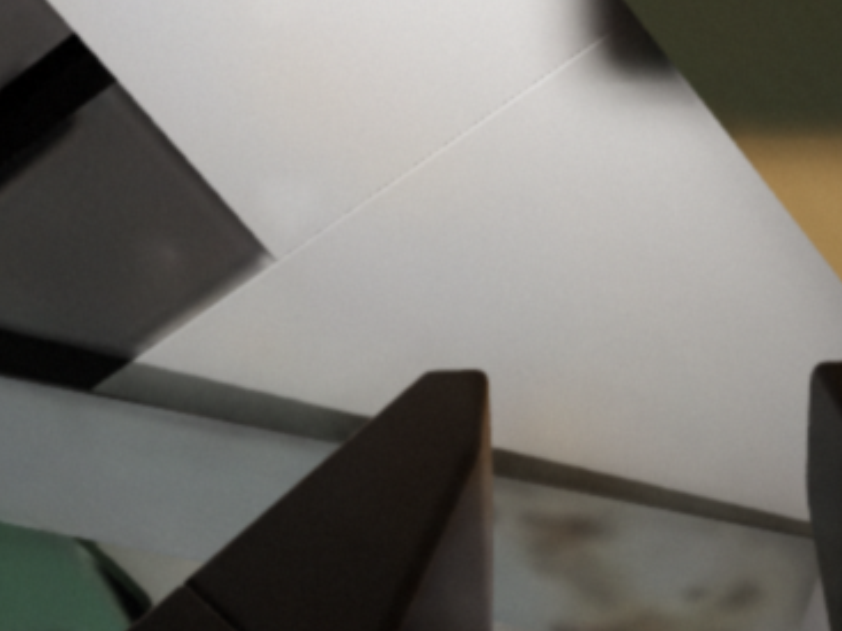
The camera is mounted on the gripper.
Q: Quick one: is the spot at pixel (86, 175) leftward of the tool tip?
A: Yes
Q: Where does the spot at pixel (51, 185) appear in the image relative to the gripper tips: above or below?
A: Above
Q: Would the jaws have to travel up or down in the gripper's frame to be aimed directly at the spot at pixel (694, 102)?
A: Down
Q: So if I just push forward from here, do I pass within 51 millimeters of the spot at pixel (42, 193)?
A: No
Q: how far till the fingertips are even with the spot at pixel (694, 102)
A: Around 13.4 centimeters
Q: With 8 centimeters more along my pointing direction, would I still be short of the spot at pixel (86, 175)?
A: Yes
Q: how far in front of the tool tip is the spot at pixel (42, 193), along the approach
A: Around 16.1 centimeters
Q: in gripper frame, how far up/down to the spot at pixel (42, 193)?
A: Down 4.6 centimeters
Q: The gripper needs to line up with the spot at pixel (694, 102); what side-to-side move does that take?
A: Right 1.7 centimeters
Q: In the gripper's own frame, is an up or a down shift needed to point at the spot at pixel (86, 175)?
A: Down
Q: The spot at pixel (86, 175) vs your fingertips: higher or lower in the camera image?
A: Higher
